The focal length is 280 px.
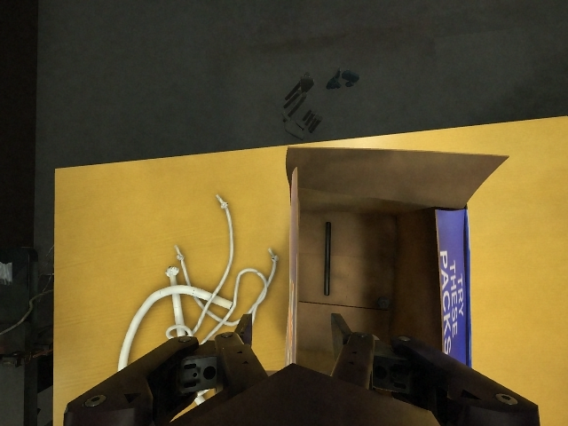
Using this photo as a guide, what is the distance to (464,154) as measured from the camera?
7.89 inches

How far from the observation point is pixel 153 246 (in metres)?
0.516

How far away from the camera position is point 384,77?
1520 millimetres

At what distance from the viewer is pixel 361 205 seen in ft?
1.279

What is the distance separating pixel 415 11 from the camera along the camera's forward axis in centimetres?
154.0

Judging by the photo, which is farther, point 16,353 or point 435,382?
point 16,353

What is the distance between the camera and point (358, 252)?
1.580ft

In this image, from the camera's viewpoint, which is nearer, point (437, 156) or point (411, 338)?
point (411, 338)

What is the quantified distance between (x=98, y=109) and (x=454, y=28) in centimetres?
202.1

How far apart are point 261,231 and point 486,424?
43.3 cm

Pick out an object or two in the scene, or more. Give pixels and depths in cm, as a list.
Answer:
- thin black rod [327,248]: 47.7 cm
- curved thick white rope [176,288]: 47.6 cm
- thin white rope [222,320]: 47.9 cm

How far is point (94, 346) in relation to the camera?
50.7 centimetres

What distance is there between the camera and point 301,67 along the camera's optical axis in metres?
1.564

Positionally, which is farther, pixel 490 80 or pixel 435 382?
pixel 490 80

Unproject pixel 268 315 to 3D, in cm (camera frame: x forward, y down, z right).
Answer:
(48.7, 17.6, -2.7)

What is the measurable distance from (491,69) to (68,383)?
2.043 m

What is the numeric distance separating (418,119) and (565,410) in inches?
52.79

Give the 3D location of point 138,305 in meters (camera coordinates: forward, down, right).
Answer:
(0.507, 0.166, -0.259)
